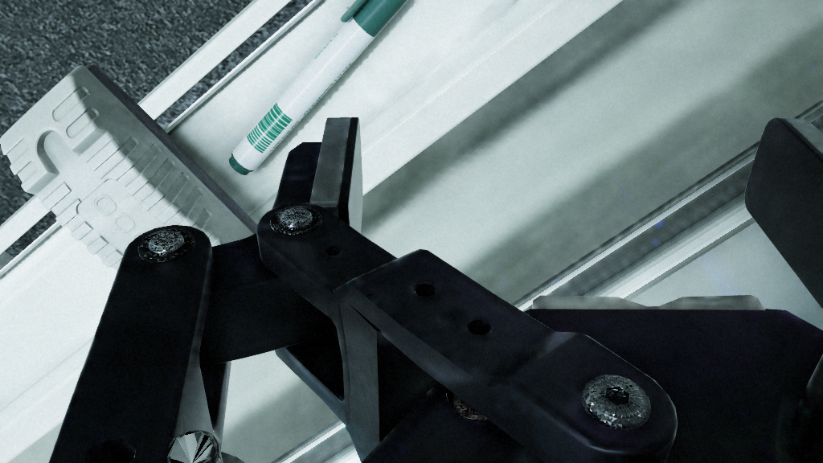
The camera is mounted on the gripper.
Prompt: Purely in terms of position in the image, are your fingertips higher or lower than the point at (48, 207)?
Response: Higher

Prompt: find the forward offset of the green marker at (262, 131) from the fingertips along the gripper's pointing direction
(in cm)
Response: About 21.3 cm

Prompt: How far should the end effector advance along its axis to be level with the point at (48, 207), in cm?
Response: About 15.6 cm

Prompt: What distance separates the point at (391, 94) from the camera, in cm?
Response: About 41.3 cm

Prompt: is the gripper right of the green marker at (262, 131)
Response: Yep

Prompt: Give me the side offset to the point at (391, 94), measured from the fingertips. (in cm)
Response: 3.9 cm left

